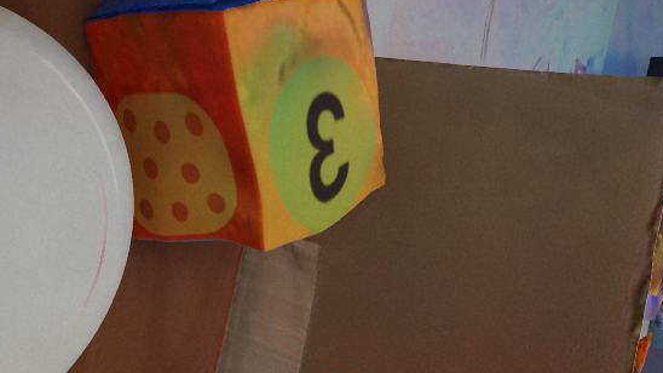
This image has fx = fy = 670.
Q1. Checking: how far is the multicoloured soft cube at x=282, y=110 from pixel x=386, y=67?
[A] 8.9 centimetres
[B] 14.0 centimetres
A1. B

Q2. Checking: how far is pixel x=551, y=319 from pixel x=172, y=357?
[A] 46.7 centimetres
[B] 27.8 centimetres
[C] 16.5 centimetres
A2. C

Q3. Checking: how far is pixel x=457, y=319 from pixel x=133, y=244?
[A] 7.4 centimetres
[B] 14.8 centimetres
[C] 29.5 centimetres
A3. B

Q4. Checking: how far is pixel x=16, y=277 from pixel x=499, y=112?
[A] 11.6 centimetres
[B] 23.1 centimetres
A4. B

Q5. I'm trying to tell which is farther from the camera, pixel x=172, y=357 or pixel x=16, y=277.
[A] pixel x=172, y=357
[B] pixel x=16, y=277
A5. A

Q6. which one closer to camera, the multicoloured soft cube at x=282, y=110 or pixel x=386, y=67?
[A] the multicoloured soft cube at x=282, y=110
[B] pixel x=386, y=67
A6. A

